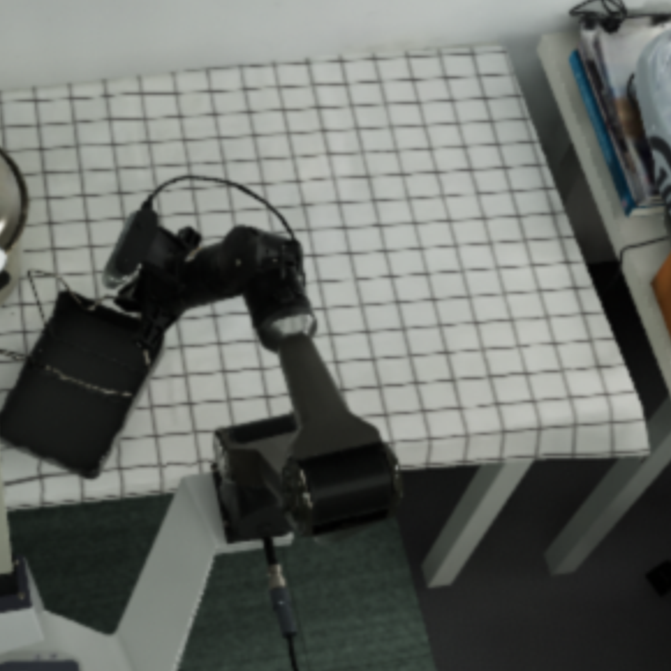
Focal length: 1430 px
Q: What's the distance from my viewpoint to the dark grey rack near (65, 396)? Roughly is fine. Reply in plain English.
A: I'd estimate 5 ft.
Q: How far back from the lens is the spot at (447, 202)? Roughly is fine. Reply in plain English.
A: Maybe 6 ft.
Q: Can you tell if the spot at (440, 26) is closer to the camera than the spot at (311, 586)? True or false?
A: True
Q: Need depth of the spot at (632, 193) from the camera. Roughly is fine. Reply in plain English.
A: The depth is 6 ft.
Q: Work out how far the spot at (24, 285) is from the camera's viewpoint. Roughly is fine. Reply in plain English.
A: That's 6 ft.
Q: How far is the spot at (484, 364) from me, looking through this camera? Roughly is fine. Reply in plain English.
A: The camera is 6 ft from the spot at (484, 364).
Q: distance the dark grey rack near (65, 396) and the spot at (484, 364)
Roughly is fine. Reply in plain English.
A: They're about 2 ft apart.
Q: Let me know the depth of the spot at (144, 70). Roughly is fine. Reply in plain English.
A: About 6 ft.
